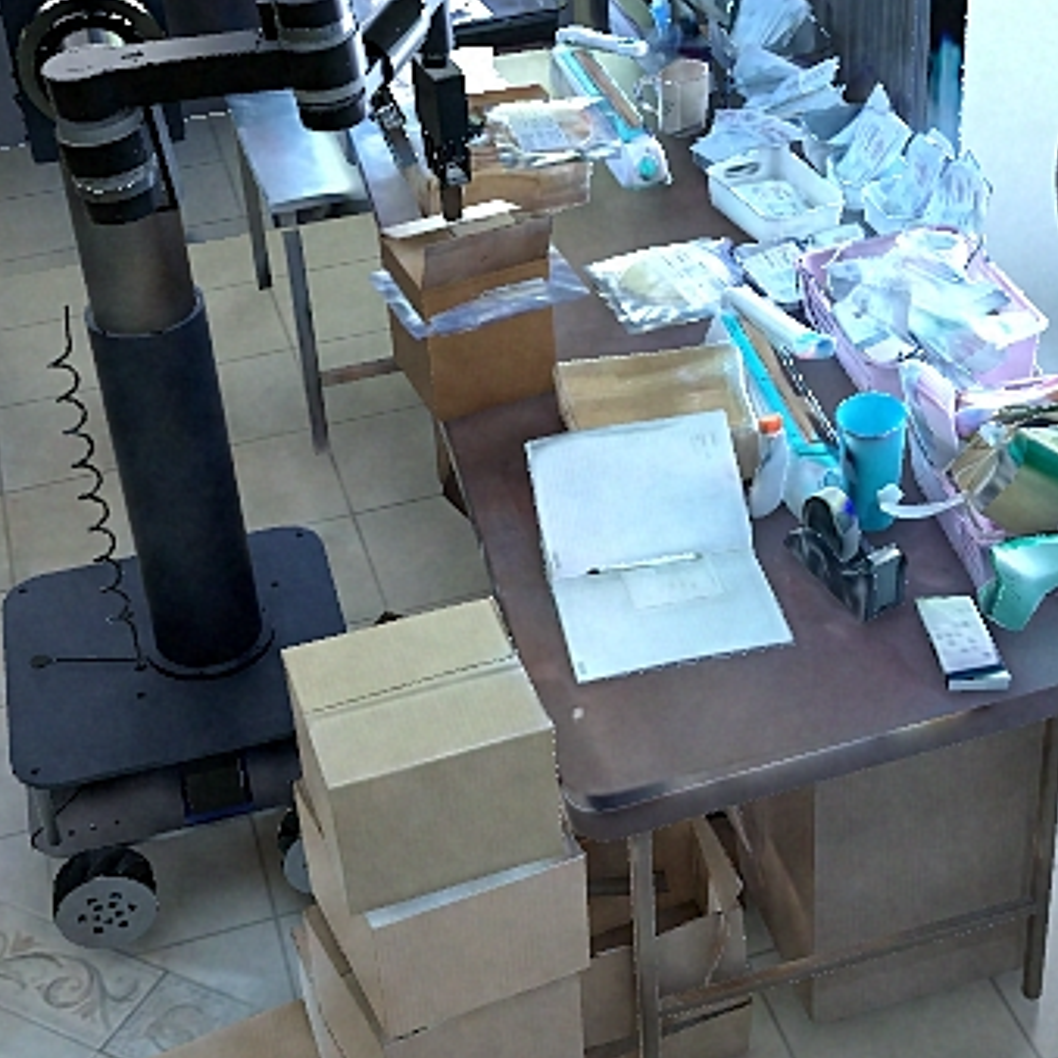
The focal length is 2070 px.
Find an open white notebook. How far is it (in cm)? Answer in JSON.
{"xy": [644, 475], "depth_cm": 244.4}
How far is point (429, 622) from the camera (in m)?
2.161
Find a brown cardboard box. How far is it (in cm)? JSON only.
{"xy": [475, 254], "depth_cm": 255.1}
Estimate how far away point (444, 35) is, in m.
2.505
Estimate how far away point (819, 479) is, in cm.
245.3
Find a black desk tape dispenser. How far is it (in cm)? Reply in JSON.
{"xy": [859, 575], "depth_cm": 228.8}
